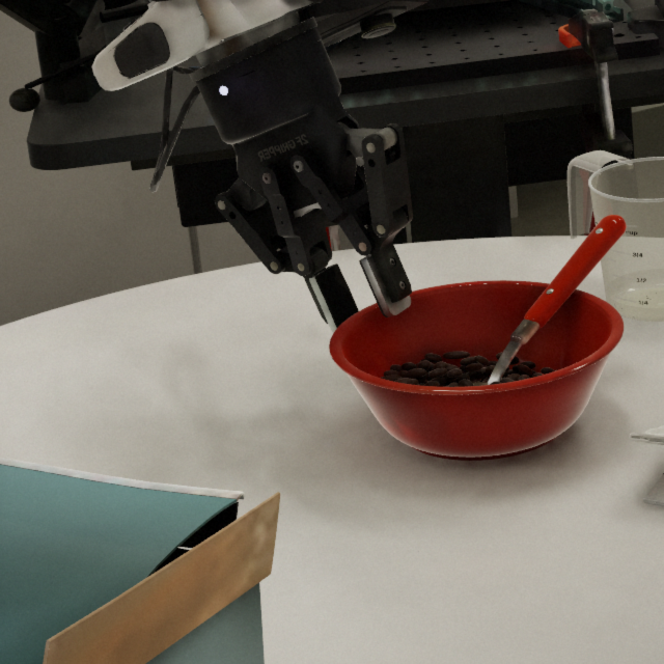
how far is the point at (618, 321) from the red handled spoon at pixel (579, 270) in real life
Report lengths in feet.

0.2 ft

Tell me the distance from the camera to the red handled spoon at pixel (579, 270). Report lengths in feet.

4.1 ft

please estimate depth for the white towel at pixel (644, 437)
Report lengths in feet.

3.7 ft

Is it the case that the point at (618, 321) lies farther from the camera than the point at (468, 611)? Reply YES or NO.

YES

